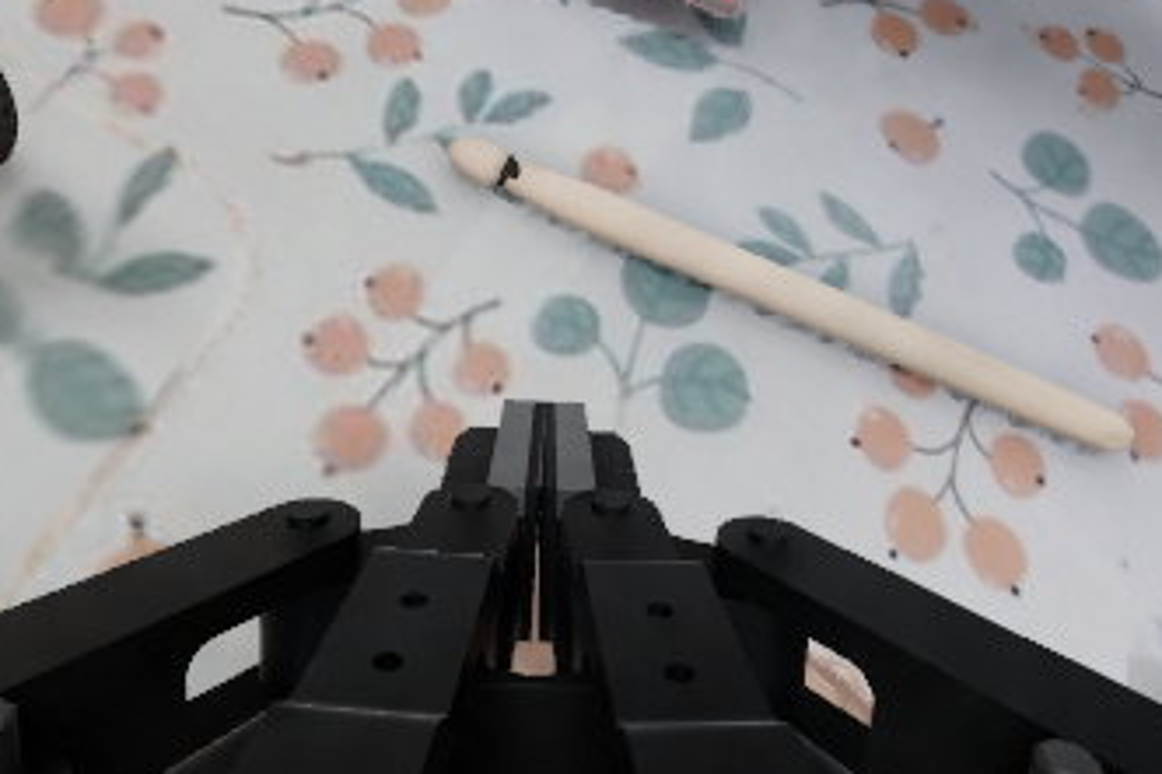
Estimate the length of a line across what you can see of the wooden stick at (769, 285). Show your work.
Actual size ~ 24.2 cm
Edges: (448, 148), (1130, 440)
Size in the image = sqrt((1130 - 448)**2 + (440 - 148)**2) = 742 px
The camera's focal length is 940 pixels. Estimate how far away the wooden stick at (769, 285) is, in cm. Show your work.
Depth = focal length * actual size / size in the image = 940 * 24.2 / 742 = 30.7 cm
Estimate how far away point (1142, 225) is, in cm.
37.8
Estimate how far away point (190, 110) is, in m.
0.308
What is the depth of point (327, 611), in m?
0.105
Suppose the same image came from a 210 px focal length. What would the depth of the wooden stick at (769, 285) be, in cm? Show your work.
Depth = focal length * actual size / size in the image = 210 * 24.2 / 742 = 6.8 cm
